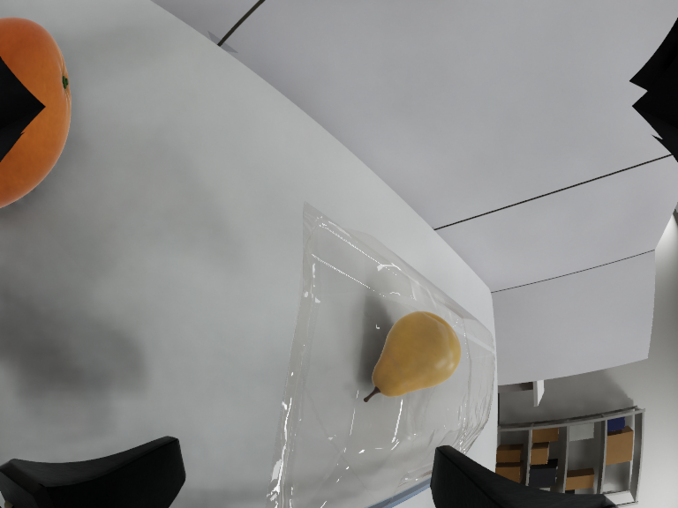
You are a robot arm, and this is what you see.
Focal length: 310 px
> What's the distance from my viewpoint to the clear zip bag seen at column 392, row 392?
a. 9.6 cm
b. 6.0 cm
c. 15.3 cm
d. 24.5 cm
c
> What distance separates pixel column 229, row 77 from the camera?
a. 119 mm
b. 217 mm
b
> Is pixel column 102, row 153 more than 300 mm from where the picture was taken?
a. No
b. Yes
a
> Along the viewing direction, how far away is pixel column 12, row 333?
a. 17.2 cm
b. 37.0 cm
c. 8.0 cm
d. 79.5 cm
c
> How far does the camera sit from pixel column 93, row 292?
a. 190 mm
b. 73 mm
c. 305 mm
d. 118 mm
d
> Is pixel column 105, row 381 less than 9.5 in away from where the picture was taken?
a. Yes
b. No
a
